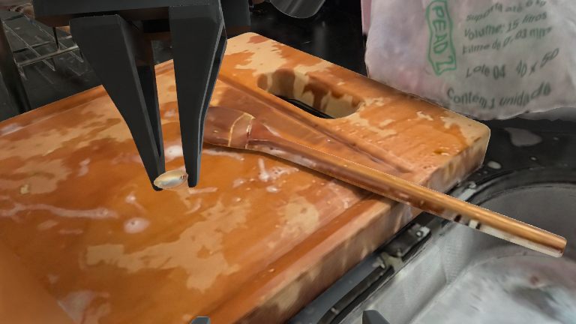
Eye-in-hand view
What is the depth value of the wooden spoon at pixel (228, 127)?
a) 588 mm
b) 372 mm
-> b)
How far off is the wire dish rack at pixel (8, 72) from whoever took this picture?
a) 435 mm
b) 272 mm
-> a)
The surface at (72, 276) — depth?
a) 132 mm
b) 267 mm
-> b)
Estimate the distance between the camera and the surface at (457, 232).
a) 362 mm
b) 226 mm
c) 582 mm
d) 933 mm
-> a)
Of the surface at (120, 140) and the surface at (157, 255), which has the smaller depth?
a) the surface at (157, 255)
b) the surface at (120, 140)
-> a)
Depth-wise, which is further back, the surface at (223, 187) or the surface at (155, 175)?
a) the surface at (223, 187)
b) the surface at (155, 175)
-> a)
